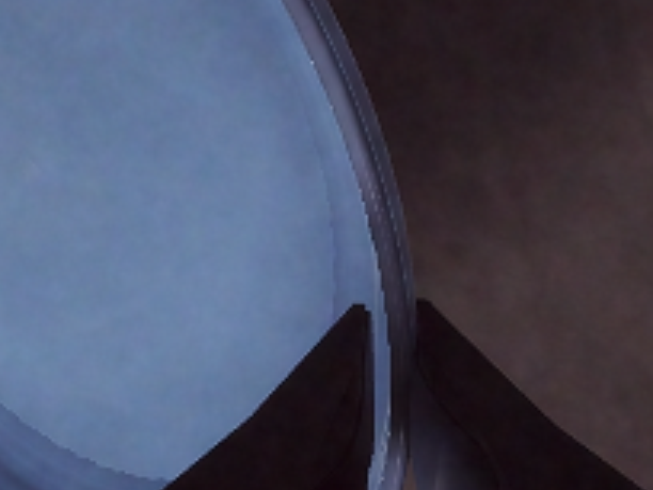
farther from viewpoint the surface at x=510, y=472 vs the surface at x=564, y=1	The surface at x=564, y=1.
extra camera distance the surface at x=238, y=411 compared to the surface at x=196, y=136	2.5 cm.
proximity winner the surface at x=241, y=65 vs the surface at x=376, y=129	The surface at x=376, y=129.
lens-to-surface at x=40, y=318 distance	20.6 cm.
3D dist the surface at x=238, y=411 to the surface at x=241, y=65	7.2 cm.
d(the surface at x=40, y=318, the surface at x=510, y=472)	14.3 cm.
